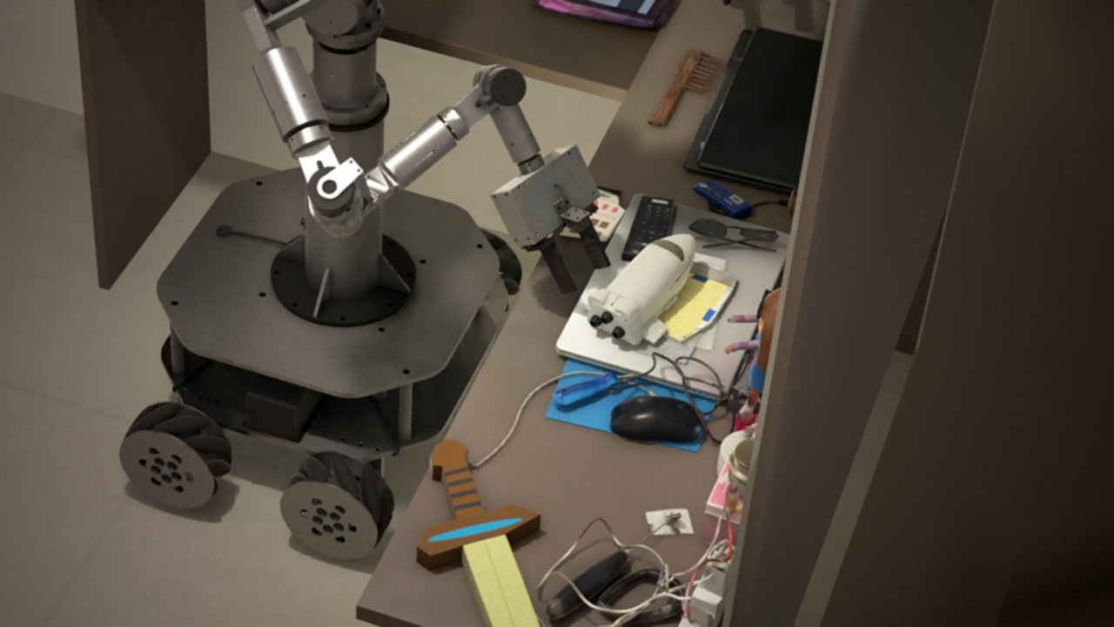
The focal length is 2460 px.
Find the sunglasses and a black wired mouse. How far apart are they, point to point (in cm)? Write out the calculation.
Sunglasses: pixel (707, 230), depth: about 359.2 cm
Black wired mouse: pixel (647, 425), depth: about 330.3 cm
Gap in the image plane: about 28.8 cm
Depth gap = 359.2 - 330.3 = 28.9 cm
Straight-line distance = sqrt(gap in the image plane^2 + depth gap^2) = sqrt(28.8^2 + 28.9^2) = 40.8 cm
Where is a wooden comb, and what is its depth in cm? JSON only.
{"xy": [682, 74], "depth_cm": 392.0}
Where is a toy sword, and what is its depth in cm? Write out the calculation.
Position in the image: (486, 549)
Opposite edges: (424, 532), (533, 533)
Apparent span = sqrt((533 - 424)^2 + (533 - 532)^2) = 109 px
Physical span: about 14.5 cm
Depth = focal length * physical span / apparent span = 2460 * 14.5 / 109 = 327.2 cm
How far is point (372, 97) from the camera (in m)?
3.945
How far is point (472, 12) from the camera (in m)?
4.019
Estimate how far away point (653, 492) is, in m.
3.258
